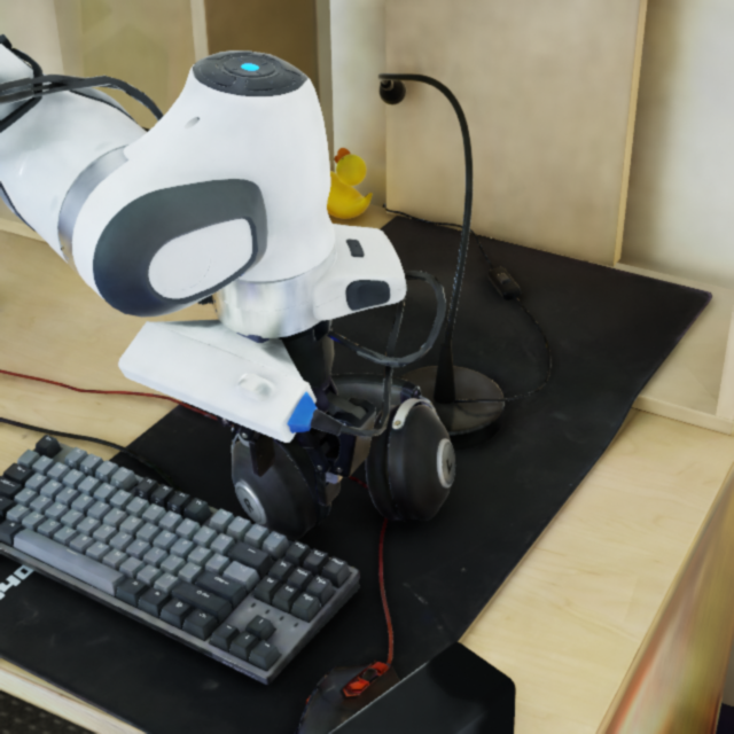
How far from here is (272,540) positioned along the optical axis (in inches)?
45.17

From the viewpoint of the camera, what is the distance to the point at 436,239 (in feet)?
5.34

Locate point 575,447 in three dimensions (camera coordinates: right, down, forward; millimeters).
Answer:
(202, 78, 1309)

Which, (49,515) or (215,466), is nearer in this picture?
(49,515)

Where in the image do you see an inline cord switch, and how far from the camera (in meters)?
(500, 280), 1.517 meters

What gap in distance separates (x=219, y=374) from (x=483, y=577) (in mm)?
390

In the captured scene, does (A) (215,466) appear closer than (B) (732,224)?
Yes

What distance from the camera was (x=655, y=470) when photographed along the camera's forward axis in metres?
1.28

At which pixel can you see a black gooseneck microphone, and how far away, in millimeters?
[466,421], 1310 millimeters

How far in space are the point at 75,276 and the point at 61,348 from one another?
15.6cm

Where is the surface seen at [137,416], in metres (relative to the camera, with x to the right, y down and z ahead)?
(-0.233, 0.051, 1.370)

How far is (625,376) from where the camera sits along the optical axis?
137.6cm

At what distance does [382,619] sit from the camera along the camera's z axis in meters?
1.12

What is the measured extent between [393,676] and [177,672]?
174 millimetres

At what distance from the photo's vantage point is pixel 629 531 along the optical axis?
121.2 centimetres

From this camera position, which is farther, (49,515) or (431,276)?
(49,515)

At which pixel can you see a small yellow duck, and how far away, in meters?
(354,172), 1.645 meters

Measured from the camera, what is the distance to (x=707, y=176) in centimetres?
152.1

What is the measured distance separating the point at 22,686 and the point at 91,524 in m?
0.16

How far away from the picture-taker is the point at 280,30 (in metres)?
1.53
